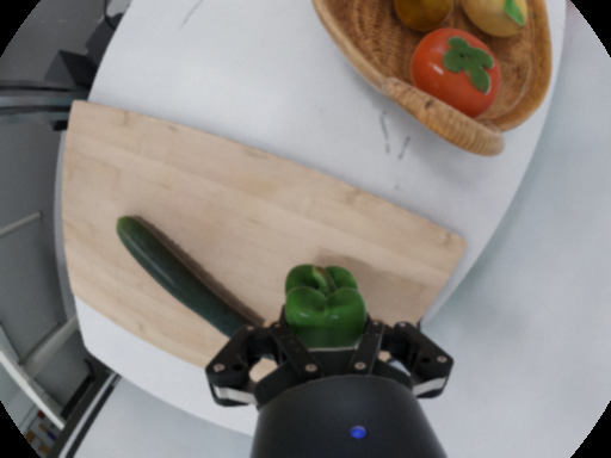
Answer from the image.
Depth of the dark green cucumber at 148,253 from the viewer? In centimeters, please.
About 22.1 centimeters from the camera.

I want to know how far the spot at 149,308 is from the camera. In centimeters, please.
Estimated at 29.4 centimeters.

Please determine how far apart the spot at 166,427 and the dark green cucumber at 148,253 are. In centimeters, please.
~89.1 centimeters

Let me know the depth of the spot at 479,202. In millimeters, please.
247 millimeters from the camera.

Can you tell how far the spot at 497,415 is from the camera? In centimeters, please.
Roughly 19.8 centimeters.

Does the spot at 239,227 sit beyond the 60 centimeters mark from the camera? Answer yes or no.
No.

